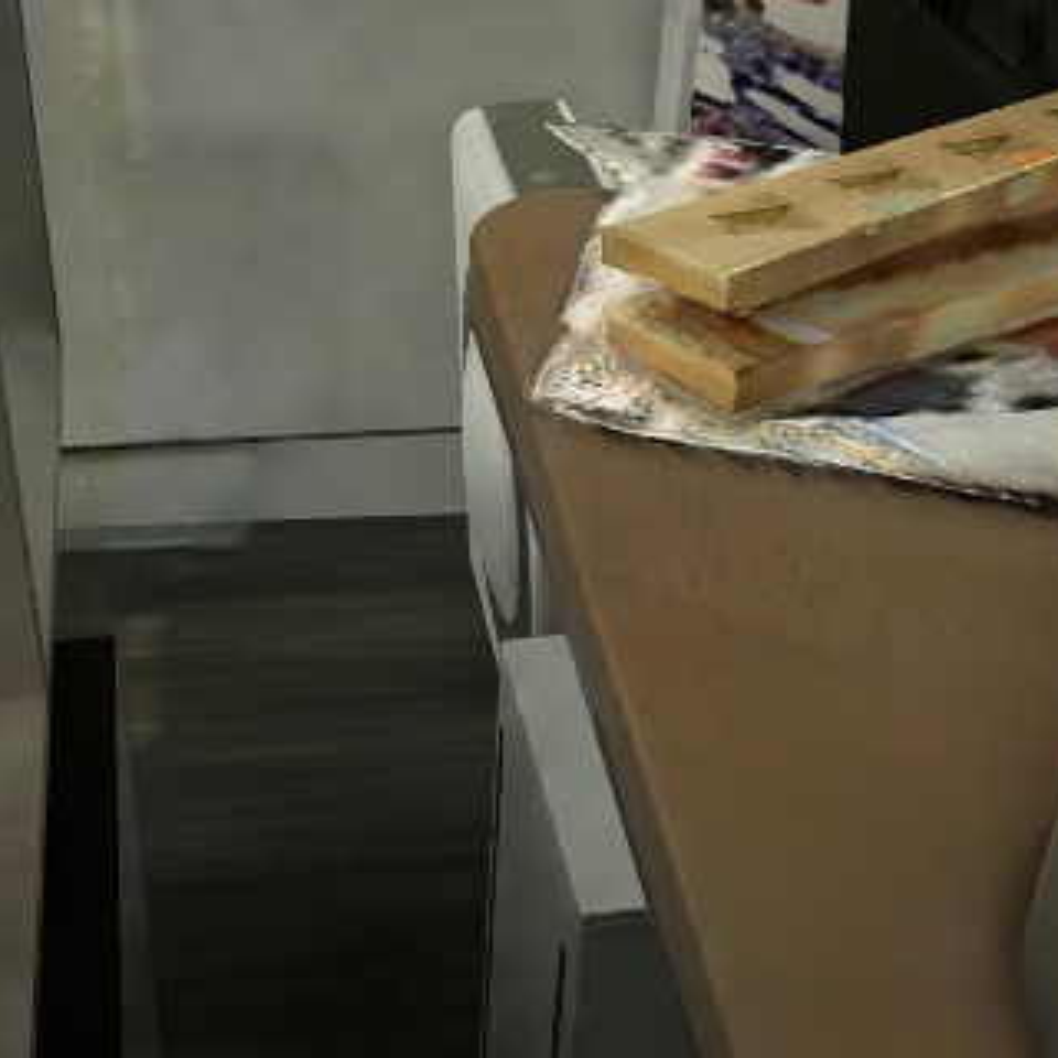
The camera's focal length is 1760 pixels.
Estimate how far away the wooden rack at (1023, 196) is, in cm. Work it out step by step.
Actual size ~ 6.7 cm
Edge pixels: (876, 145), (936, 346)
Size in pixels = sqrt((936 - 876)**2 + (346 - 145)**2) = 210 px
Depth = focal length * actual size / size in pixels = 1760 * 6.7 / 210 = 56.2 cm
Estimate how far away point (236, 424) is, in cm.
179.7
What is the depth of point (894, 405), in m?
0.50
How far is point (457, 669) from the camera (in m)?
1.60
